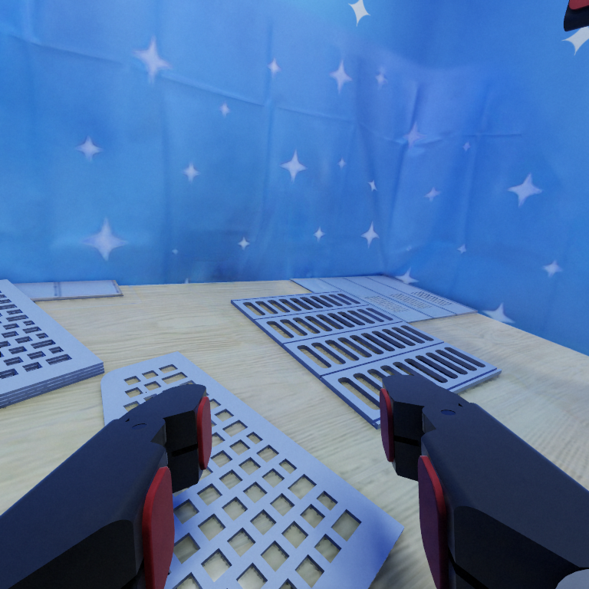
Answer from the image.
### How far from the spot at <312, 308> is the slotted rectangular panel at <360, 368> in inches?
Approx. 7.6 in.

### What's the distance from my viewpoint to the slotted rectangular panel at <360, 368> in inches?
Approx. 15.5 in.

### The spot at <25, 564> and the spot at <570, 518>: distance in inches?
Approx. 5.0 in.

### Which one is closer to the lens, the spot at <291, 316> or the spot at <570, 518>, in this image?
The spot at <570, 518>.

